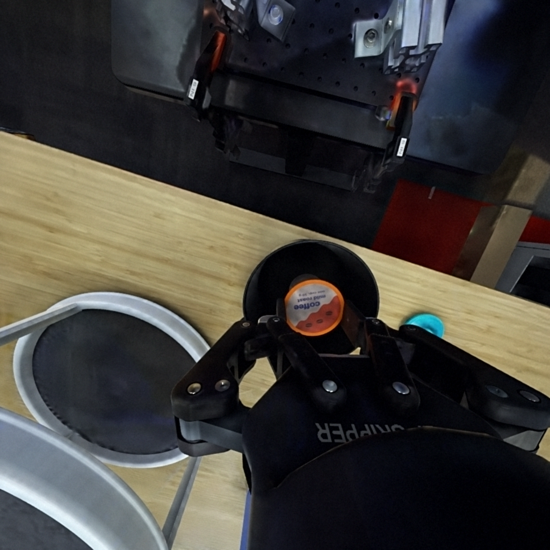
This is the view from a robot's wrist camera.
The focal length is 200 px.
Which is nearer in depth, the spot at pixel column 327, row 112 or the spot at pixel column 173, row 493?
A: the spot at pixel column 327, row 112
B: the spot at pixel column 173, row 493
A
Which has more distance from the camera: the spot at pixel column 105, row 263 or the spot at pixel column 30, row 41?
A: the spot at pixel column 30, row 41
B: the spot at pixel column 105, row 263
A
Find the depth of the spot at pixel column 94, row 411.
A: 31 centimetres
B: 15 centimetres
A
